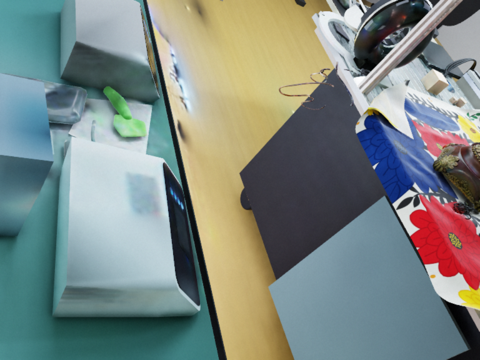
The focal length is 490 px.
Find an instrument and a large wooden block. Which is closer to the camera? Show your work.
Instrument: pixel (145, 256), depth ≈ 56.9 cm
Large wooden block: pixel (434, 85), depth ≈ 175.5 cm
Comparison: 56.9 < 175.5
Closer: instrument
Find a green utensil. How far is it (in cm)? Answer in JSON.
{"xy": [128, 130], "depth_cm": 77.7}
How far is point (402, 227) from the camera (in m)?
1.267
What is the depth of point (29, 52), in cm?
78.0
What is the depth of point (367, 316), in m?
1.328
